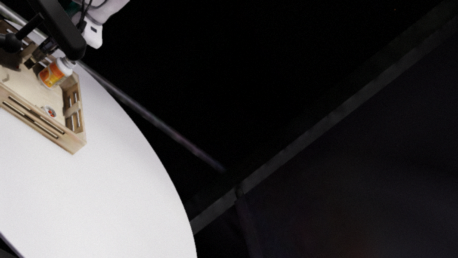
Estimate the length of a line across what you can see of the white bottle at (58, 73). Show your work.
Actual size ≈ 5.5 cm
Edge pixels: (50, 63), (64, 80)
Apparent size = √((64 − 50)² + (80 − 63)²) = 22 px
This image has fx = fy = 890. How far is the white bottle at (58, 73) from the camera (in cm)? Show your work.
Distance = focal length × actual size ÷ apparent size = 890 × 5.5 ÷ 22 = 222.5 cm
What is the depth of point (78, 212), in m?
2.041
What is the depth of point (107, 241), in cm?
206.7
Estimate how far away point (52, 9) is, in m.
1.383
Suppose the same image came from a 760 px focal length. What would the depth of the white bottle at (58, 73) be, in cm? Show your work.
Distance = focal length × actual size ÷ apparent size = 760 × 5.5 ÷ 22 = 190.0 cm
